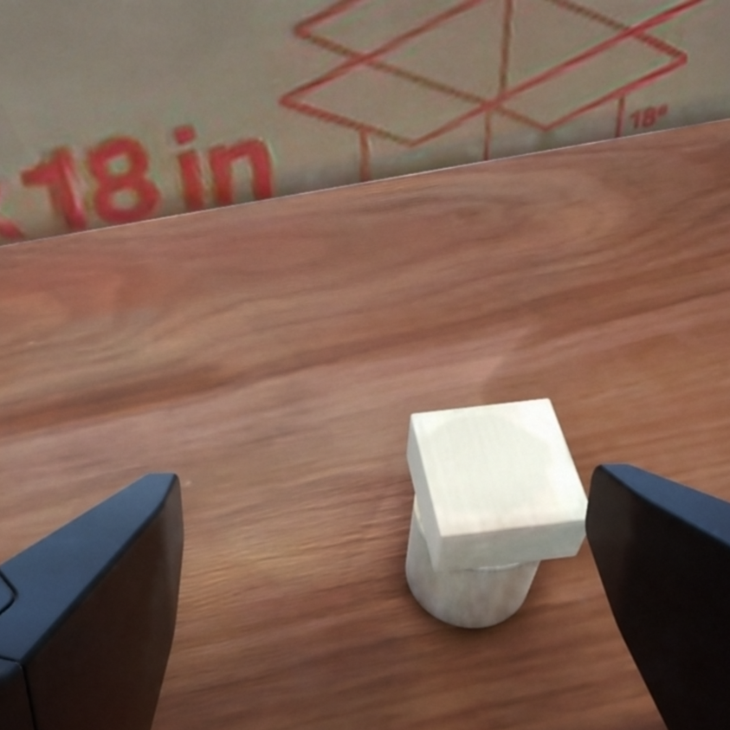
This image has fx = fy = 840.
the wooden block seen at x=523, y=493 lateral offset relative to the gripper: 0.032 meters right.
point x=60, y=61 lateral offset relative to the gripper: 0.085 meters left.
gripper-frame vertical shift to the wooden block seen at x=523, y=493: 0.020 meters down.
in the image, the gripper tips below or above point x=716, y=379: Below.
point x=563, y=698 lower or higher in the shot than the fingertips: Lower.
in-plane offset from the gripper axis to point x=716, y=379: 0.106 meters right / 0.025 meters down.
